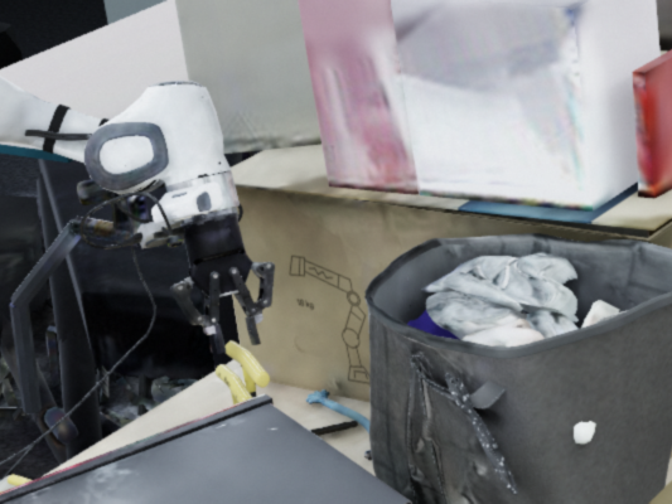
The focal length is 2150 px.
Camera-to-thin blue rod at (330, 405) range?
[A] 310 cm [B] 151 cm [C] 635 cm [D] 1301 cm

A

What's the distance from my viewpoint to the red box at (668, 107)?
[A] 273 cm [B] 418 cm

A

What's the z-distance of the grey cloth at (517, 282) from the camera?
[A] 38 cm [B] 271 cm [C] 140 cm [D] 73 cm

B

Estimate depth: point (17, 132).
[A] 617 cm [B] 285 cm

B

